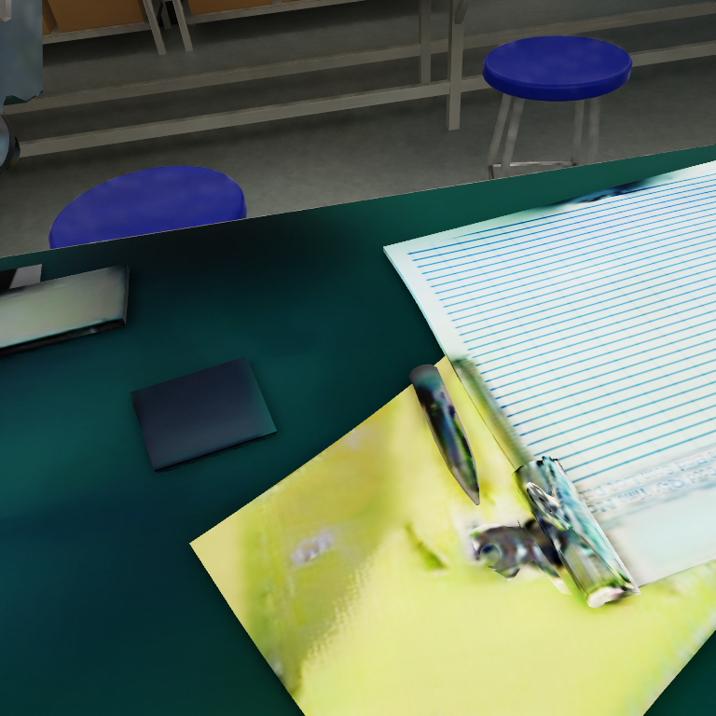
Q: depth of the dark grey square card located at x=175, y=432
A: 10.3 in.
Q: The grey flat bar located at x=81, y=301 — depth?
A: 13.0 in.
Q: How far back from the lens is the metal clipboard clip located at x=601, y=570?
A: 7.6 in.
Q: i need the depth for pixel x=43, y=564
A: 8.8 in.
Q: I want to know how far the dark pen located at x=464, y=471 is from the camera.
A: 9.0 in.
Q: What's the distance to pixel x=266, y=587 from the camera position?
A: 8.2 in.
Q: Can you estimate how far the dark grey square card located at x=175, y=432 is from pixel x=654, y=262?
A: 10.4 in.
